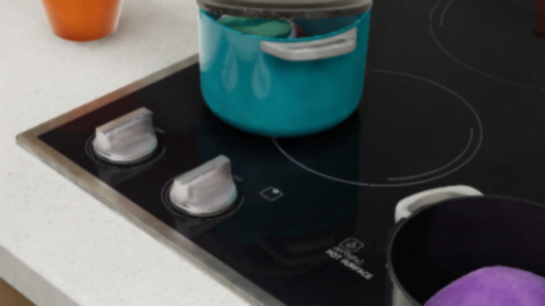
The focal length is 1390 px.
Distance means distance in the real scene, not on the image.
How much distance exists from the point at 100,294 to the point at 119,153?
0.415ft

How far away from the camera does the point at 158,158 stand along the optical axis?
88.8 cm

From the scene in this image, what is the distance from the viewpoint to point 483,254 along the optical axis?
0.752 m

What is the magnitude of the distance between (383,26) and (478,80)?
98 millimetres

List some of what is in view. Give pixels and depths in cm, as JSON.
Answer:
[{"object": "stove knob", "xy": [198, 190], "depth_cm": 83.9}]

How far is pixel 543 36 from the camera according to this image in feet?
3.380

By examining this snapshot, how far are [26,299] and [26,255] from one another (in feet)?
0.225

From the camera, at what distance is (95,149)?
88.7 centimetres

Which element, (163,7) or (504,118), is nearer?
(504,118)

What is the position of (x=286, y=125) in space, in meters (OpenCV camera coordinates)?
(0.009, -0.017, 0.892)

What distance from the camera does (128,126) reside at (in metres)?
0.884

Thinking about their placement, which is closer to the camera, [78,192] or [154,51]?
[78,192]

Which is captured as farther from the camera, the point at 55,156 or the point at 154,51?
the point at 154,51

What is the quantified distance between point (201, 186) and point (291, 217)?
2.24 inches

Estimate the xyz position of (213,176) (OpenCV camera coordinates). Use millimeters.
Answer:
(-36, 15, 844)

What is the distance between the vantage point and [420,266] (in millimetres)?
741

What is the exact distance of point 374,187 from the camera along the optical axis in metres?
0.866

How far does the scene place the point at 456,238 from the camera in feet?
2.440
